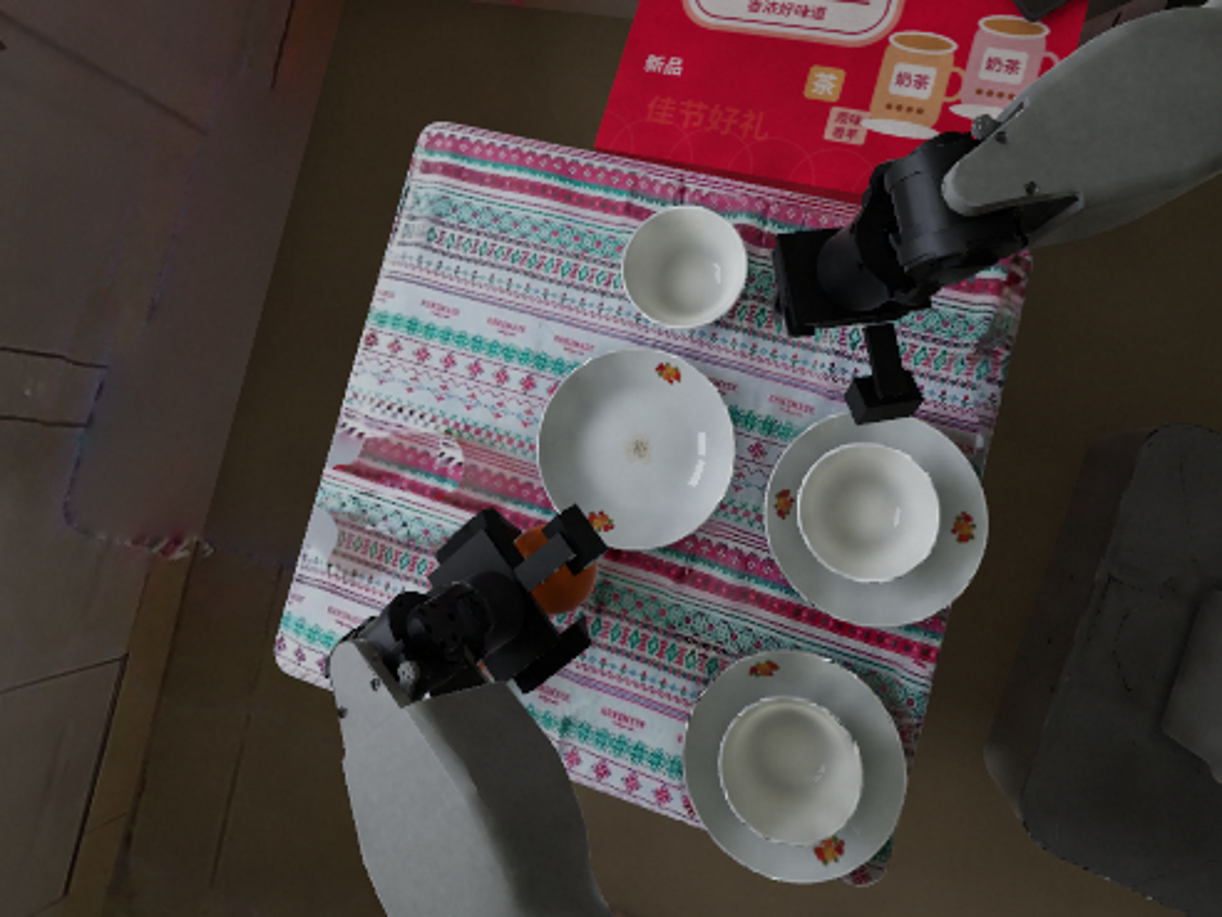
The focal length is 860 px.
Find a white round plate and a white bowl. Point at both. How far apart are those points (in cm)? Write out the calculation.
White round plate: pixel (659, 490), depth ≈ 77.8 cm
White bowl: pixel (681, 252), depth ≈ 80.1 cm
Gap in the image plane ≈ 21.8 cm
Depth gap = 80.1 - 77.8 = 2.3 cm
Straight-line distance = sqrt(gap in the image plane^2 + depth gap^2) = sqrt(21.8^2 + 2.3^2) = 21.9 cm
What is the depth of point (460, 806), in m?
0.456
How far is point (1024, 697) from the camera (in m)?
1.055
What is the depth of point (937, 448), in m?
0.720
